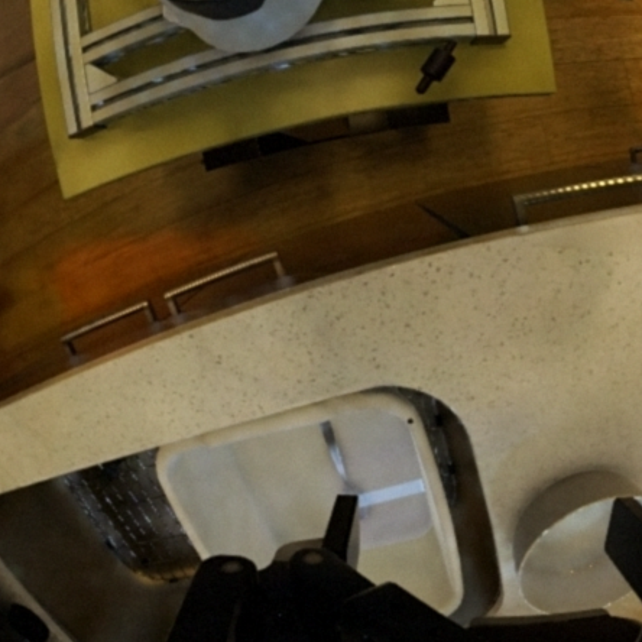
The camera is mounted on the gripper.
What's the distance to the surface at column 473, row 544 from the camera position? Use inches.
Its depth is about 25.6 inches.
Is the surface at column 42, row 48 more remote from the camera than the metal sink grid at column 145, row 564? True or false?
false
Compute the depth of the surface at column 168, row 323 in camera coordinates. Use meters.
0.601 meters, roughly.
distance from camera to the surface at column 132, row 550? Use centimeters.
Roughly 82.6 centimeters.
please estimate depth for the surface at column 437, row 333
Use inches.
It's about 16.0 inches away.
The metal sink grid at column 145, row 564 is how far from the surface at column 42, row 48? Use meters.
Around 0.860 meters, point to point.
